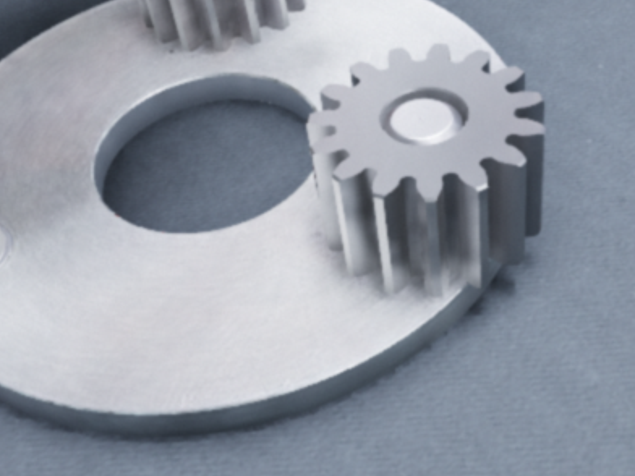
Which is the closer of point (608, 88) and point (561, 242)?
point (561, 242)

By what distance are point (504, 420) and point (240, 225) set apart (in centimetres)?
6.5

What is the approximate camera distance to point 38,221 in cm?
21.9

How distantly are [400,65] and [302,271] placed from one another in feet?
0.141

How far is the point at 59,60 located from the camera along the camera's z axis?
0.257 metres

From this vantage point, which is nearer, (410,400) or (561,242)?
(410,400)

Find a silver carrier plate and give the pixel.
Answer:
[18, 287]

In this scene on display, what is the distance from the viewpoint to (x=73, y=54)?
0.258 m

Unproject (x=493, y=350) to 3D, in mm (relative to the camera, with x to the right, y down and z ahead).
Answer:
(32, 21, 191)

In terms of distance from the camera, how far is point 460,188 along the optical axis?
0.577 ft

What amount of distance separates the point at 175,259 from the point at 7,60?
0.289ft

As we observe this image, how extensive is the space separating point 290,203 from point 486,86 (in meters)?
0.047

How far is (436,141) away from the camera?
182 millimetres

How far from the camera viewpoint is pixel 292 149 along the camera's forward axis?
236 millimetres

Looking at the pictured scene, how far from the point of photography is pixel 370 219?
18.8 centimetres

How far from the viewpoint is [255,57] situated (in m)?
0.247

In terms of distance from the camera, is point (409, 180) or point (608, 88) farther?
point (608, 88)

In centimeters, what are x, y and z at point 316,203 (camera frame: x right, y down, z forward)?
(0.0, -0.7, 21.1)
